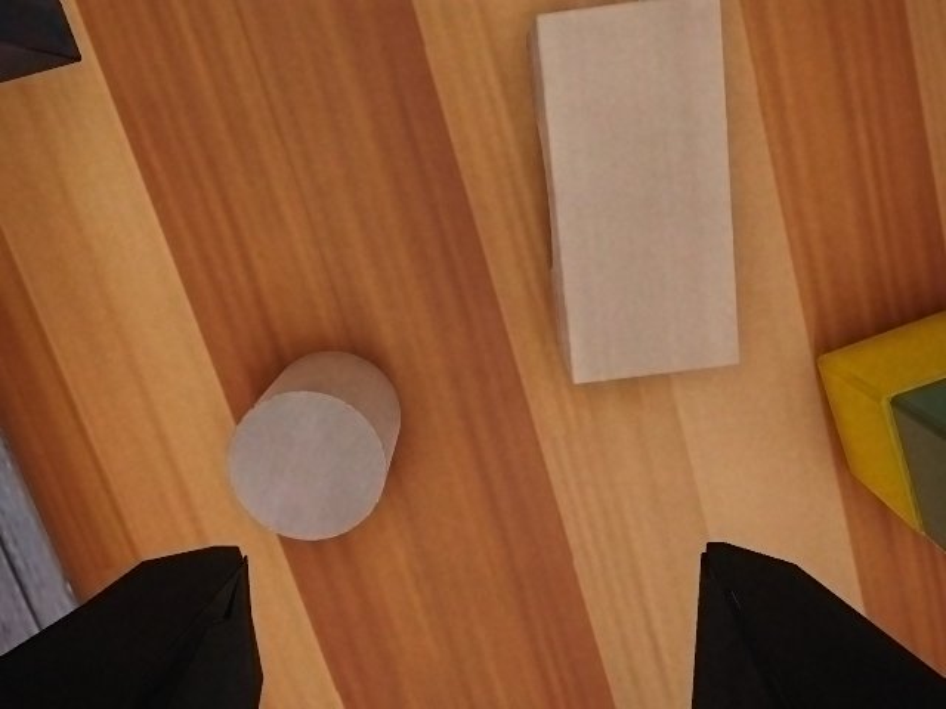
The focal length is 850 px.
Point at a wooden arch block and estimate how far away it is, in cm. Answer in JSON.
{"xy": [652, 118], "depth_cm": 13.7}
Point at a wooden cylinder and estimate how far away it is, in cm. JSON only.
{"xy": [330, 477], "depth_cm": 15.0}
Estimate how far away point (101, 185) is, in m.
0.168
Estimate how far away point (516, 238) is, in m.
0.171
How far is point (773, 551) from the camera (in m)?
0.186
